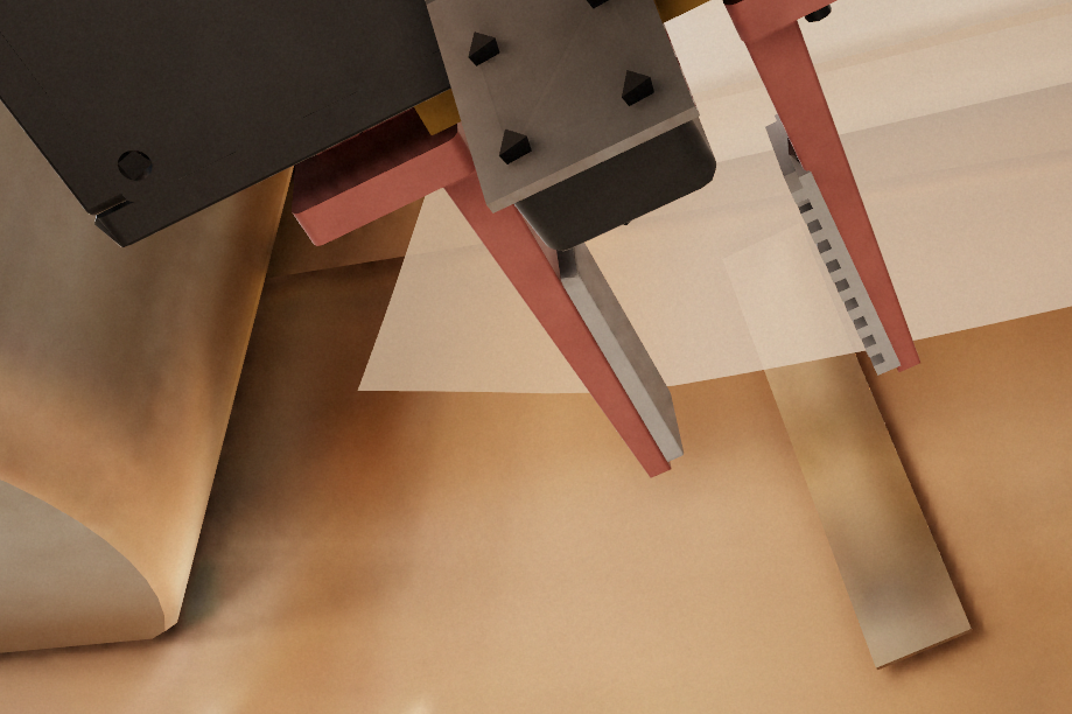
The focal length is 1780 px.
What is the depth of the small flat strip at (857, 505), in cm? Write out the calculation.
Actual span ≈ 1.8 cm
Opposite edges: (820, 520), (911, 484)
Span in pixels = √((911 - 820)² + (520 - 484)²) = 98 px
Distance from the camera = focal length × actual span / span in pixels = 1780 × 1.8 / 98 = 32.7 cm
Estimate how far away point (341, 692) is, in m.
0.365
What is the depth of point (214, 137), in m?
0.238
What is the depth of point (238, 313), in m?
0.406
